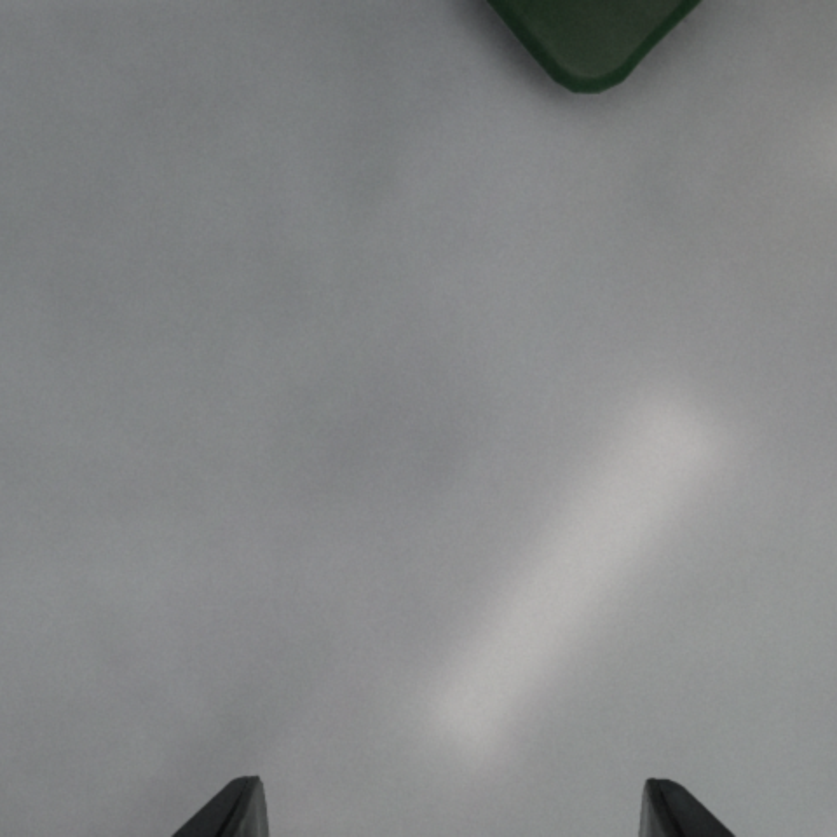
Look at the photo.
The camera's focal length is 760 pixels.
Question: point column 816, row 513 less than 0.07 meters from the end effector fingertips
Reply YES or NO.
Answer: NO.

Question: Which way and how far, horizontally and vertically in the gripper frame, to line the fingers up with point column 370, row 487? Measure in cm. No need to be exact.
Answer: The gripper should go 1 centimeter to the left and 2 centimeters up.

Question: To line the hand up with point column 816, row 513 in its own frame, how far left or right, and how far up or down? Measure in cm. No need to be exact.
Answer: 7 centimeters to the right, then 1 centimeter up.

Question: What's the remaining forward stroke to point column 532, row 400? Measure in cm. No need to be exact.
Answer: Approx. 6 centimeters.

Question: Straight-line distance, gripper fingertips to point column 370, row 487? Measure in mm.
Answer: Approx. 64 millimeters.

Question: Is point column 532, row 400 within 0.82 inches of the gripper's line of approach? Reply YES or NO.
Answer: NO.

